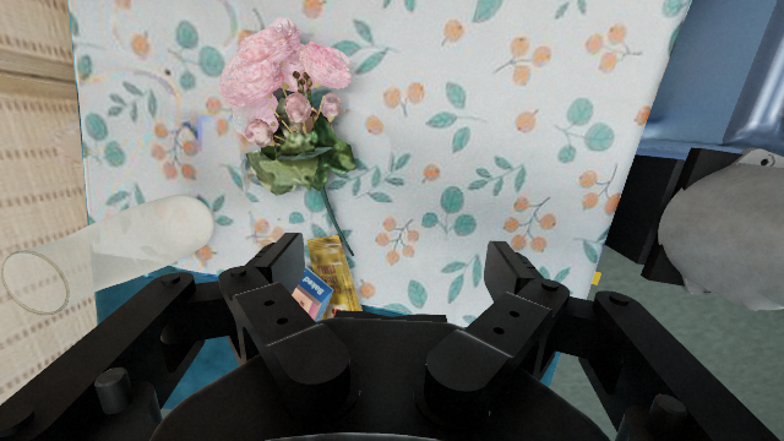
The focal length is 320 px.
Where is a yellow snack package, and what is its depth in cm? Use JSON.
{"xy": [330, 262], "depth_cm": 43.8}
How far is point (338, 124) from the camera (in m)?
0.405
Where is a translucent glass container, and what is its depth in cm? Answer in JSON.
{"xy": [151, 237], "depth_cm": 34.7}
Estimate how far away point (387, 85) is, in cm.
38.8
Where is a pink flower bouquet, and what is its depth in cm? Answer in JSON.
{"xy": [254, 66], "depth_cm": 30.7}
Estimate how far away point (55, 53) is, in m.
0.556
